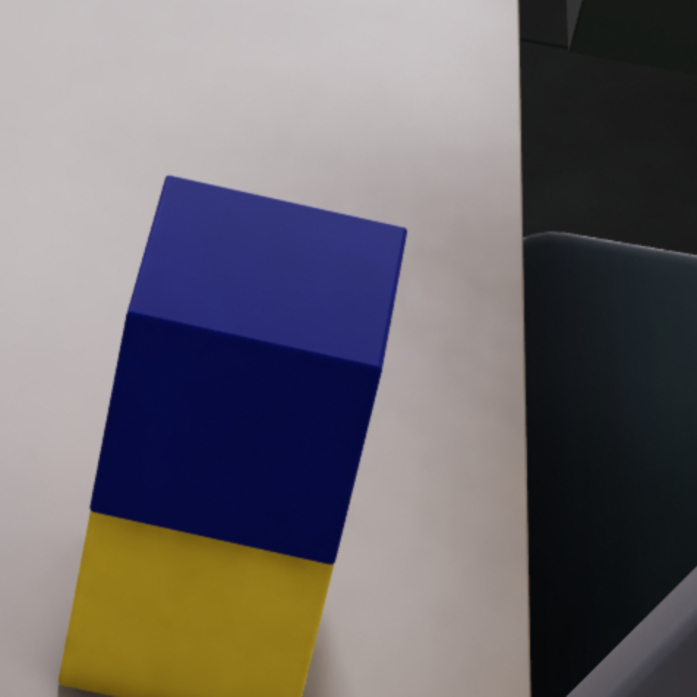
Q: Depth to the blue cube at (300, 322), please.
A: Roughly 0.851m
Q: Depth to the point at (66, 302), please.
A: Roughly 1.043m
Q: Depth to the point at (227, 117), please.
A: Roughly 1.134m
Q: Depth to the point at (507, 95), please.
A: Roughly 1.175m
Q: Depth to the point at (106, 336), please.
A: Roughly 1.034m
Q: Depth to the point at (514, 489), please.
A: Roughly 1.013m
Q: Tell me: the point at (391, 625) or the point at (337, 166), which is nearer the camera?
A: The point at (391, 625)
